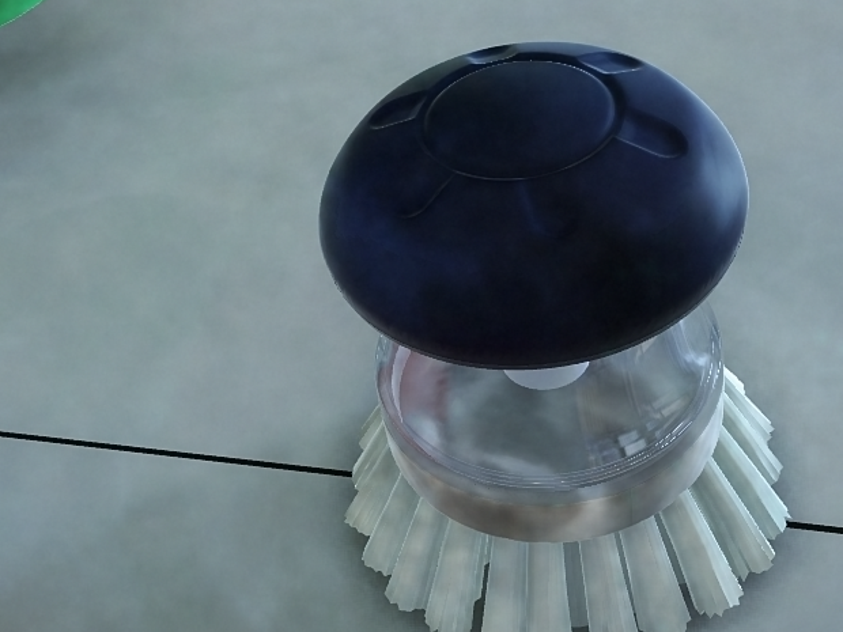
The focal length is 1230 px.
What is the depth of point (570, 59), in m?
0.168
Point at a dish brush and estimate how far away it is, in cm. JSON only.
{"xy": [603, 216], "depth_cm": 14.8}
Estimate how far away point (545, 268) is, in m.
0.146
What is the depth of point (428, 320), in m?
0.152
